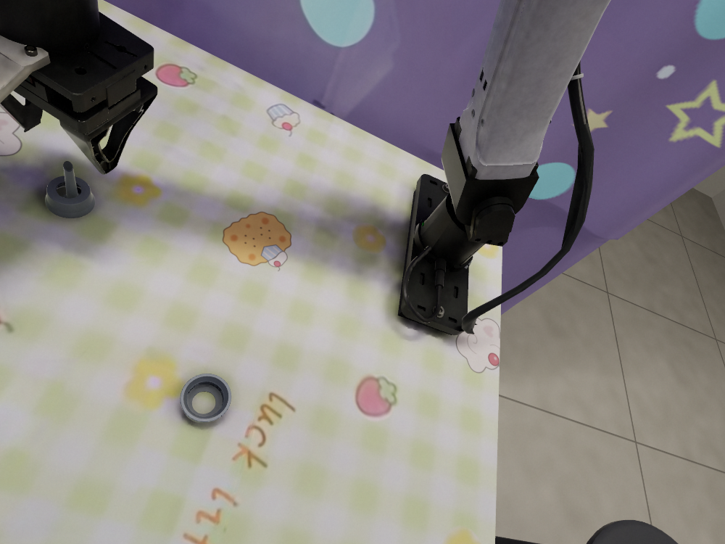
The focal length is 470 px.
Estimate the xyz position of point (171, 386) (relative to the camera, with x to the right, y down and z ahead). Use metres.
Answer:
(-0.145, 0.087, 0.352)

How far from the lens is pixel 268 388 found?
38.1 centimetres

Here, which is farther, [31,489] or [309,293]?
[309,293]

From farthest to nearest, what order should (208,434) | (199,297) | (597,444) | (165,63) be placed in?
1. (597,444)
2. (165,63)
3. (199,297)
4. (208,434)

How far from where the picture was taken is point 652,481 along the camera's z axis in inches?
57.90

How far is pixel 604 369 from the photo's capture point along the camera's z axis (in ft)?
5.399

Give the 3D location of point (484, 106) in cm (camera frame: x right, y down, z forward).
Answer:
(8.9, -12.0, 33.8)

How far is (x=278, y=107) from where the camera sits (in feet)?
1.829

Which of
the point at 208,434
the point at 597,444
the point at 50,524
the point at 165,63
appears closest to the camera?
the point at 50,524

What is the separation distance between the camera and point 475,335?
49.8cm

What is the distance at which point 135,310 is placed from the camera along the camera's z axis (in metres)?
0.370

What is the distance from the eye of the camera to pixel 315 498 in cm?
35.2

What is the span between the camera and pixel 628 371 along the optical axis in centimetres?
169.0

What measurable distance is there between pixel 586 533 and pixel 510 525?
258mm

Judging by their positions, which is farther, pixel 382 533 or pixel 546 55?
pixel 382 533

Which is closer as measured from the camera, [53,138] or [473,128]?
[473,128]

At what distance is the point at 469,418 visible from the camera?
442mm

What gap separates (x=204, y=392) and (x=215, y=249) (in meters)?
0.132

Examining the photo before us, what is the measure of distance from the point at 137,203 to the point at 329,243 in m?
0.183

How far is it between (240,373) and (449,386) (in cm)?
20.1

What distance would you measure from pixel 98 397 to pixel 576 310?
5.679 ft

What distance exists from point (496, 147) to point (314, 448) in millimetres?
274

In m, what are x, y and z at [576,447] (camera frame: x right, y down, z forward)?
(0.655, 0.535, 1.422)
